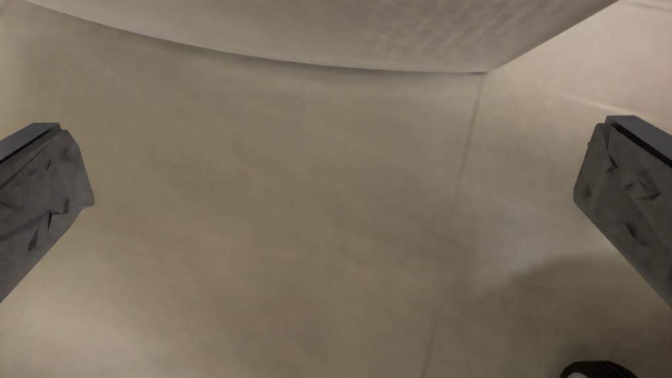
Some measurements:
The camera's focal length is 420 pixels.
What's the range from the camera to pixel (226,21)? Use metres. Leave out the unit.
0.37
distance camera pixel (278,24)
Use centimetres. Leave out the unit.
35
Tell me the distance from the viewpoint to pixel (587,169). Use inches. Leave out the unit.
3
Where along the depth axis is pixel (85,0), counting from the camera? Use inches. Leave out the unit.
15
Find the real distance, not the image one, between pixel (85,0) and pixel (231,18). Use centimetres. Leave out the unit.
15
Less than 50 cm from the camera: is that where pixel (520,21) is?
yep
